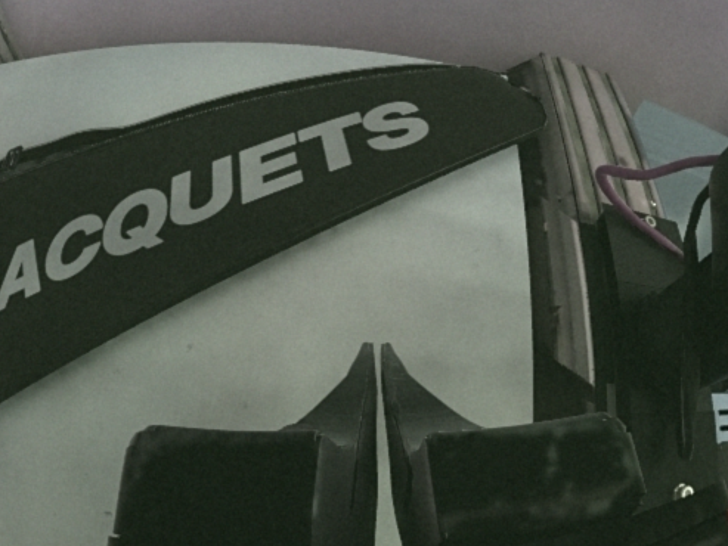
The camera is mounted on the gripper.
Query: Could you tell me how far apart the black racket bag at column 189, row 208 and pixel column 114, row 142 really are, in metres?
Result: distance from the black racket bag at column 189, row 208 to pixel column 114, row 142 is roughly 0.105 metres
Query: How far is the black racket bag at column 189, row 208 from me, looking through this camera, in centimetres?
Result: The estimated depth of the black racket bag at column 189, row 208 from the camera is 23.6 centimetres.
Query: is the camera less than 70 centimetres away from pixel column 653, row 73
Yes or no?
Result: Yes
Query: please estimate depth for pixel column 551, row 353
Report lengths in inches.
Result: From where the picture was taken, pixel column 551, row 353 is about 8.5 inches away.
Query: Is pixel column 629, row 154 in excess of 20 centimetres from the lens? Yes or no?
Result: Yes
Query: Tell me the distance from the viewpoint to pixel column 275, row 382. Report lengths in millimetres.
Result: The z-distance from the camera to pixel column 275, row 382 is 195 millimetres.
